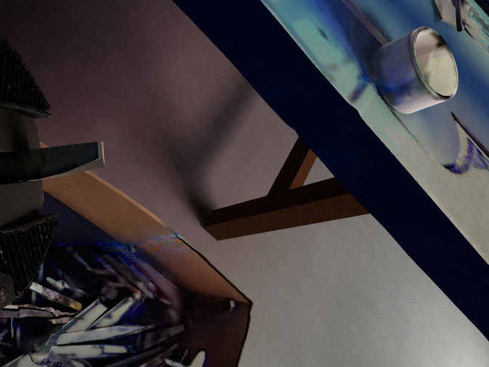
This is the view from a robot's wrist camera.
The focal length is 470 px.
**Ignoring left-right and up-down, how far ahead of the fingers along the tool axis is the steel cup? A rough figure will do.**
5 in

**What left-right and up-down translation of the end effector aligns it with the steel cup, leaving depth alone? A rough figure will do.**
8 in to the right; 2 in up

